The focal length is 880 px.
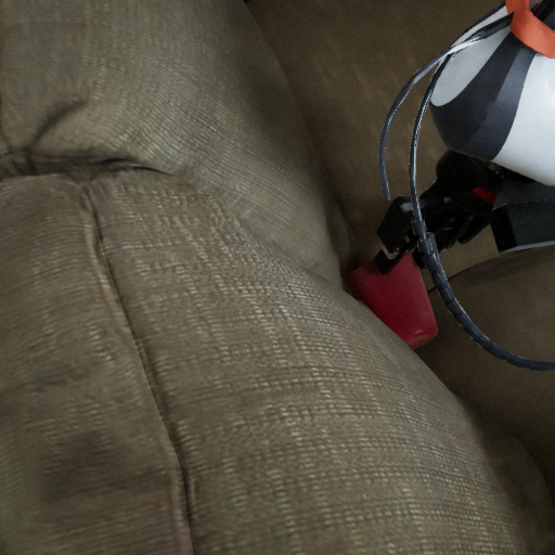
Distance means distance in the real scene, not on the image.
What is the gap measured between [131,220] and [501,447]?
1.215 feet

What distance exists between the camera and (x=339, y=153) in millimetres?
1042

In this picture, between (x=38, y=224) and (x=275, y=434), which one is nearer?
(x=275, y=434)

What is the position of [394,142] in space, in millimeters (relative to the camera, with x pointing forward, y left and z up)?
(1040, -138, 160)

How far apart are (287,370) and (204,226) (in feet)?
0.400

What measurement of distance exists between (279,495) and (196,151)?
1.052ft

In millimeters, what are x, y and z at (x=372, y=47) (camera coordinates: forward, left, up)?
(1112, -120, 292)

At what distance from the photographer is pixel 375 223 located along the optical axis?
3.282 ft

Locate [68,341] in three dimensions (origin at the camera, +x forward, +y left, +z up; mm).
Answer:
(540, 128, -40)

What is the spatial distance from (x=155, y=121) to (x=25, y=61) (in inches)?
4.08

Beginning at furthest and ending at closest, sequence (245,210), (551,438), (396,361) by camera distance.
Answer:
(551,438) → (245,210) → (396,361)

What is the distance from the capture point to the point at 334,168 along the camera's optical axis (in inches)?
40.59

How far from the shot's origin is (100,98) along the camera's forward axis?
0.637m

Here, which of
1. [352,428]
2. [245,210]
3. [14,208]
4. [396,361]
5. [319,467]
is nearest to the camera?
[319,467]

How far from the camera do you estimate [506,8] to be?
0.595 metres

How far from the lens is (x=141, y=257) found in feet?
1.866

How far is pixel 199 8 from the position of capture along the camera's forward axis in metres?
0.771

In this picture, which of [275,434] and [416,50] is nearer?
[275,434]

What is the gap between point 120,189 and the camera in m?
0.607

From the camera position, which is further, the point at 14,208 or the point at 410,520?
the point at 14,208

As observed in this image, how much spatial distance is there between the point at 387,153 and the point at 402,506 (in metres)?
0.587

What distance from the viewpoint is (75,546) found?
1.579 ft

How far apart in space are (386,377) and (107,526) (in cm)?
22.9
